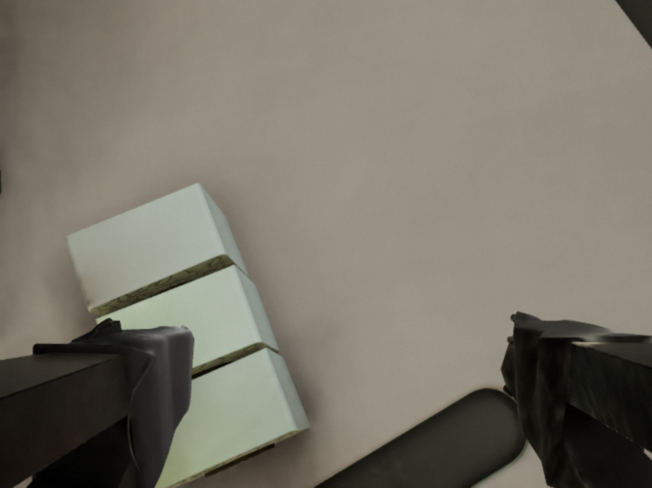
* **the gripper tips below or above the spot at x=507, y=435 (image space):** above
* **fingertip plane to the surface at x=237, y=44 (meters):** 0.121
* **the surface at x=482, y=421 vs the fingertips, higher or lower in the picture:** lower
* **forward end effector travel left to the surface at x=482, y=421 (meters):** 0.060
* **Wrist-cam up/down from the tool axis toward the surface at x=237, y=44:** up
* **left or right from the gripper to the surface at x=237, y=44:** left
